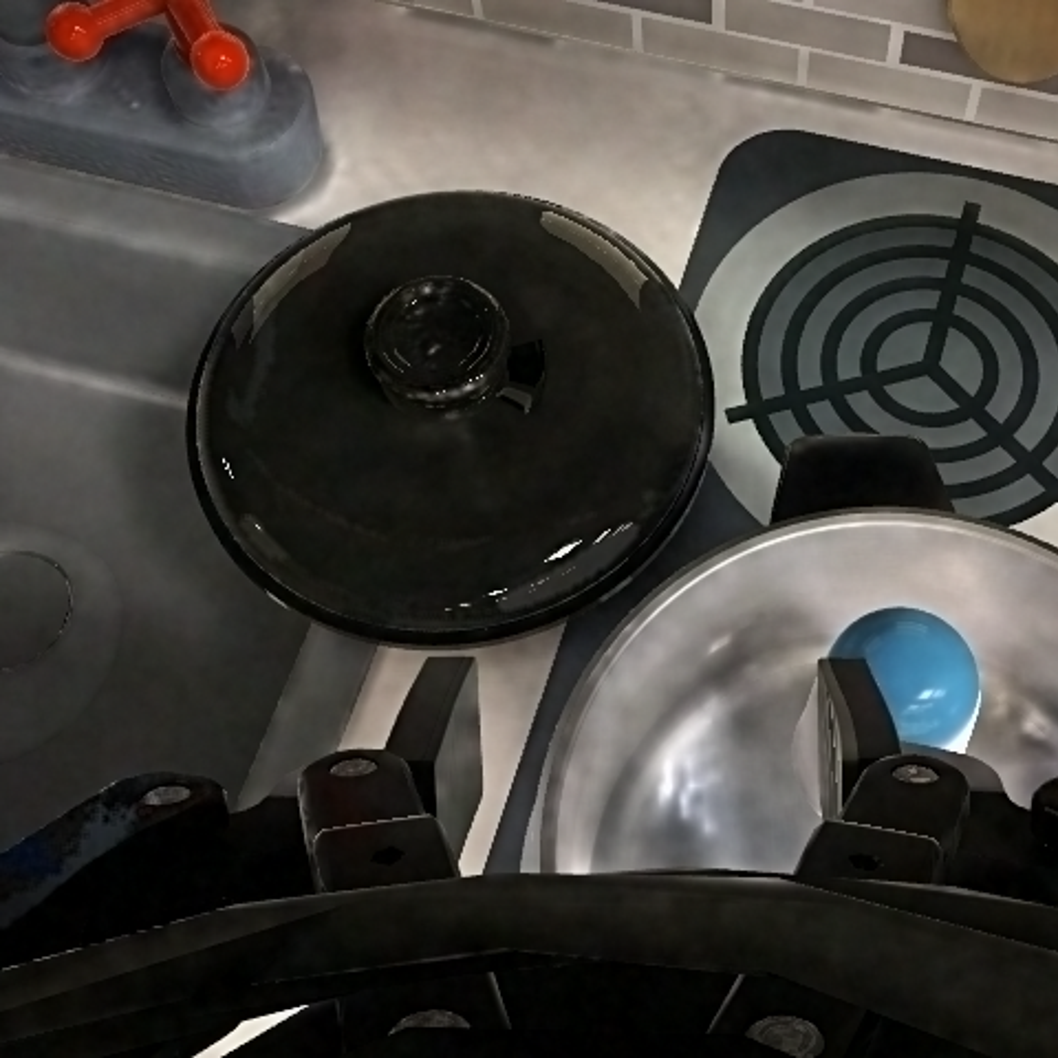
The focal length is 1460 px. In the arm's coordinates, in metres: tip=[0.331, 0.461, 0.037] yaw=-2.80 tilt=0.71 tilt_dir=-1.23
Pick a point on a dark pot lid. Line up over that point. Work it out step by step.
Dark pot lid: at (413, 358)
Going straight down, the gripper lands at: (667, 869)
Error right in the image ≈ -0.055 m
Error up in the image ≈ 0.102 m
Image right, in the arm's axes = (cos(yaw), sin(yaw)) = (cos(-2.80), sin(-2.80)) = (-0.942, -0.335)
Image up, in the arm's axes = (-sin(yaw), cos(yaw)) = (0.335, -0.942)
Move = error right × image right + error up × image up = -0.055 × (-0.942, -0.335) + 0.102 × (0.335, -0.942) = (0.086, -0.078) m
New position = tip + move = (0.331, 0.461) + (0.086, -0.078) = (0.417, 0.383) m
Distance to move = √(0.086² + (-0.078)²) = 0.116 m
Already lined up (within 0.02 m)? 0.116 ≥ 0.02, so no
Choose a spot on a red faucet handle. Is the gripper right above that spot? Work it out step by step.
Red faucet handle: at (78, 20)
Going straight down, the gripper lands at: (667, 869)
Error right in the image ≈ -0.129 m
Error up in the image ≈ 0.172 m
Image right, in the arm's axes = (cos(yaw), sin(yaw)) = (cos(-2.80), sin(-2.80)) = (-0.942, -0.335)
Image up, in the arm's axes = (-sin(yaw), cos(yaw)) = (0.335, -0.942)
Move = error right × image right + error up × image up = -0.129 × (-0.942, -0.335) + 0.172 × (0.335, -0.942) = (0.179, -0.119) m
New position = tip + move = (0.331, 0.461) + (0.179, -0.119) = (0.510, 0.342) m
Distance to move = √(0.179² + (-0.119)²) = 0.215 m
Lined up (within 0.02 m)? 0.215 ≥ 0.02, so no
